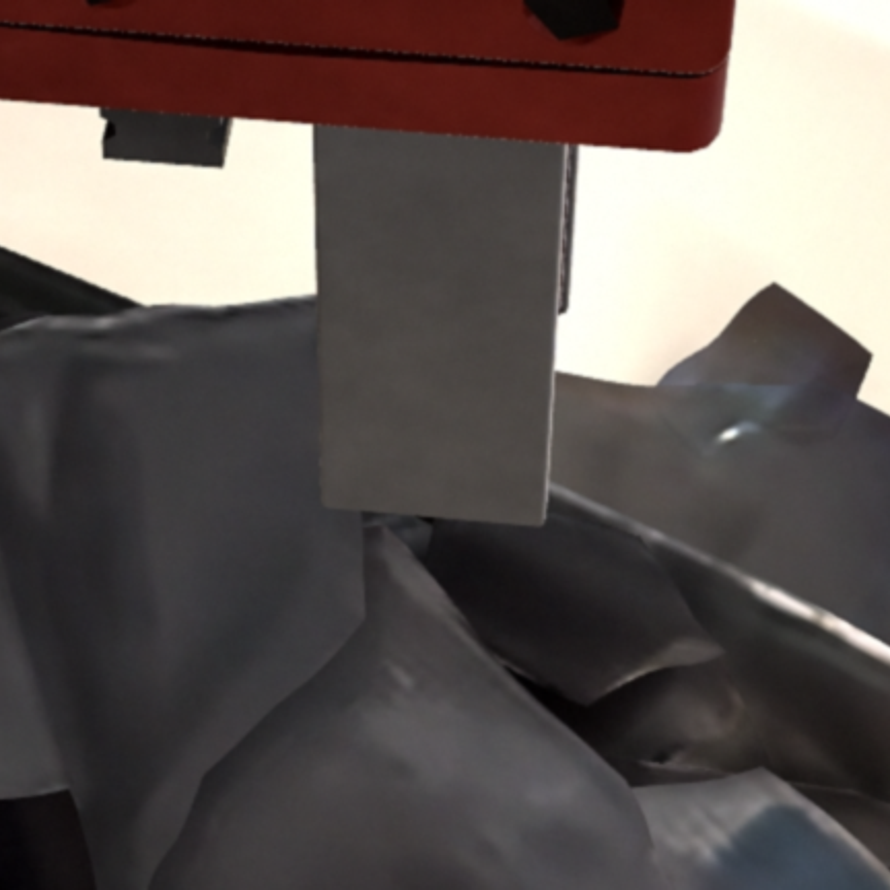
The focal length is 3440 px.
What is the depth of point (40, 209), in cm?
50.6
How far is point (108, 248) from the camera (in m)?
0.505
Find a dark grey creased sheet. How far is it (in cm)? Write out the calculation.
Pixel: (122, 542)
Edges: (59, 315), (167, 850)
Apparent size = √((167 − 59)² + (850 − 315)²) = 546 px
Physical size ≈ 6.1 cm
Depth = focal length × physical size / apparent size = 3440 × 6.1 / 546 = 38.4 cm
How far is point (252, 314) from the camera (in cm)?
38.7
